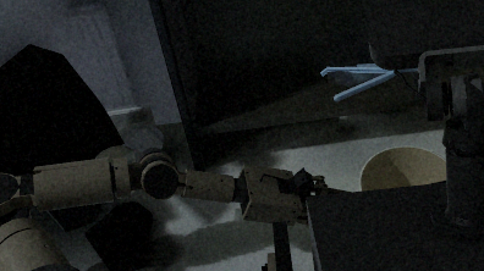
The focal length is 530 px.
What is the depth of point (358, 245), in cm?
47.9
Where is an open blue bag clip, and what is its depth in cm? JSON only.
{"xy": [358, 88], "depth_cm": 102.6}
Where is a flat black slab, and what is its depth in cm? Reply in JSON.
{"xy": [111, 243], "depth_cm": 103.6}
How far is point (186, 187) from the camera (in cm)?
79.2
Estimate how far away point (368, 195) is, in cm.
56.7
